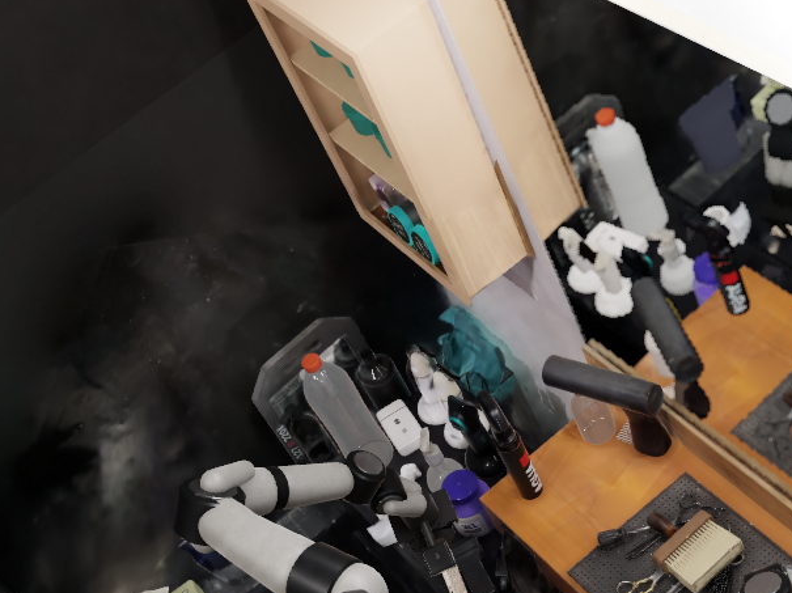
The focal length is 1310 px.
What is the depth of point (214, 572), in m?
2.640
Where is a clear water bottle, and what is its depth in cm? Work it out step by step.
Pixel: (350, 430)
Opposite edges: (328, 430), (366, 406)
Apparent span = sqrt((366 - 328)^2 + (430 - 406)^2) = 45 px
Physical span: about 8.2 cm
Distance = focal length * physical span / apparent span = 1310 * 8.2 / 45 = 238.7 cm
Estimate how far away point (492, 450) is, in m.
2.423
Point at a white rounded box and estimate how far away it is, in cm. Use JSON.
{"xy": [407, 424], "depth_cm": 253.7}
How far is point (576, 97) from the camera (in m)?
1.531
